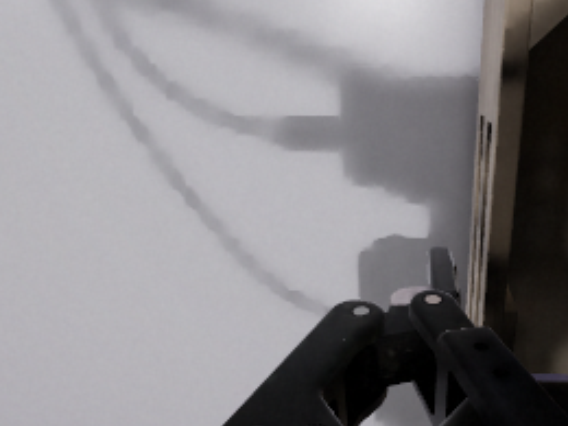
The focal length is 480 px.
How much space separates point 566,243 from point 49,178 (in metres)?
0.249

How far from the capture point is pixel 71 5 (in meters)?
0.236

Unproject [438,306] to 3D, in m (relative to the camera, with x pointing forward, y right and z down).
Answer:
(0.112, 0.039, 0.024)

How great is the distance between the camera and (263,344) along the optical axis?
267 millimetres

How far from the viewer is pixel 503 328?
17.3cm

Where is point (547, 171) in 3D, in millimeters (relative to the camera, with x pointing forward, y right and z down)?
(196, 118, -19)

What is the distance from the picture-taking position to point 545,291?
21.1 centimetres

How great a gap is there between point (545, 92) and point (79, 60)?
0.656ft

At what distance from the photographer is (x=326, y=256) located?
24.1 cm

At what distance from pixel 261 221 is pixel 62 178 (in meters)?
0.096

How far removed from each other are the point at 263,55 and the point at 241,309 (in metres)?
0.126

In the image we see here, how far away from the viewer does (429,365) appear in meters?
0.117

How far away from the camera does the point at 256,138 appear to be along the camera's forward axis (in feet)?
0.762

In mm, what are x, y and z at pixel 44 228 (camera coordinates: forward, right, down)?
(275, -113, 11)

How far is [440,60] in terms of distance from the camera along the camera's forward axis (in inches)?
7.91

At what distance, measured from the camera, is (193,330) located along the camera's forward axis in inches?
10.81

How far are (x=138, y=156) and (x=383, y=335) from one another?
0.171 m
